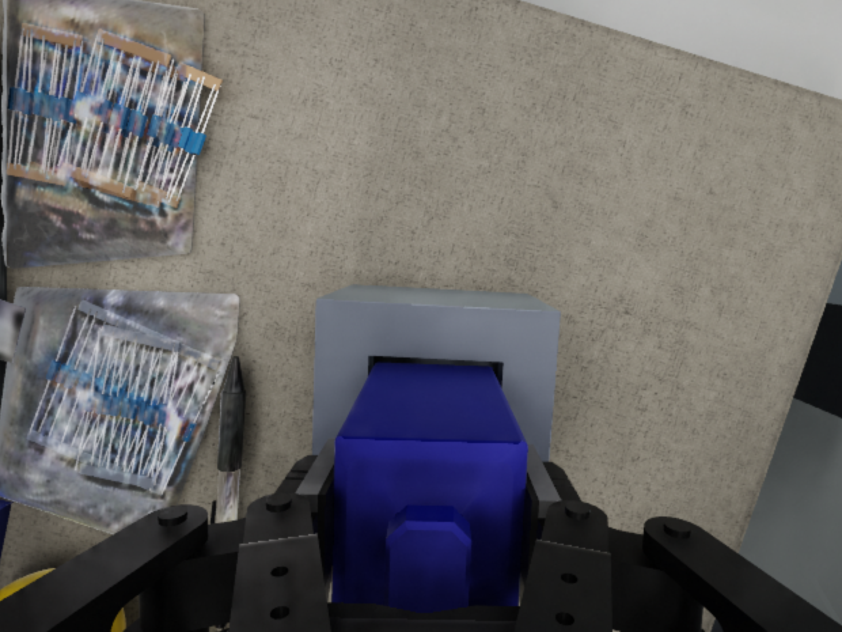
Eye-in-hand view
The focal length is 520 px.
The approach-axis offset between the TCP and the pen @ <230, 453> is 11 cm.
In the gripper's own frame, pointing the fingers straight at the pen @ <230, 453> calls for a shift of 10 cm to the left and 4 cm down.
